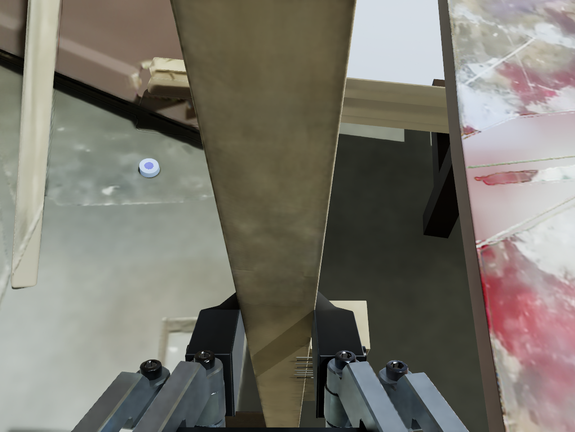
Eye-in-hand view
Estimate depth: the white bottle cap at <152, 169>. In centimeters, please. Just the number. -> 87.1
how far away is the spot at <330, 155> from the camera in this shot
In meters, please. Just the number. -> 0.094
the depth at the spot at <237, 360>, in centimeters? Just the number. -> 15.6
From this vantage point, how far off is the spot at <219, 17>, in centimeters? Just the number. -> 6.8
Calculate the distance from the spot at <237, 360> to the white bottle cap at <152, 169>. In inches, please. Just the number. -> 29.8
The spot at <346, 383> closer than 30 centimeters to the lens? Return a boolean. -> true
